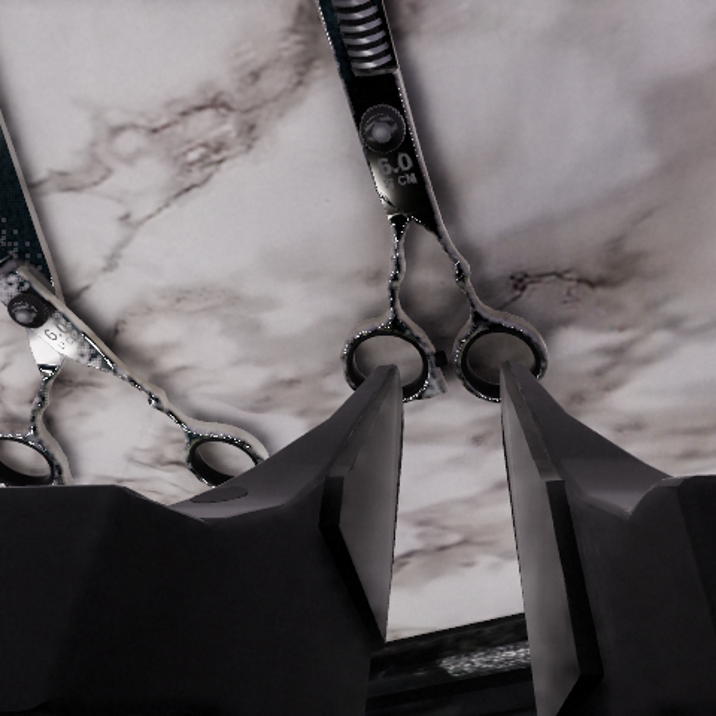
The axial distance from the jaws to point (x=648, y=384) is 1 centimetre.
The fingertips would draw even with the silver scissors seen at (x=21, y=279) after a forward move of 2 centimetres.
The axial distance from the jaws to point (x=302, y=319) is 2 centimetres.
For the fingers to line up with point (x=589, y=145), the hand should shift 3 centimetres to the right.
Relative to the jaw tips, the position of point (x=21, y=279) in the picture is higher.
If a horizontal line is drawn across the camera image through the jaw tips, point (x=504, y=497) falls below it.
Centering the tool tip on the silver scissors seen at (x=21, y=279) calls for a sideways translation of 11 centimetres to the left.
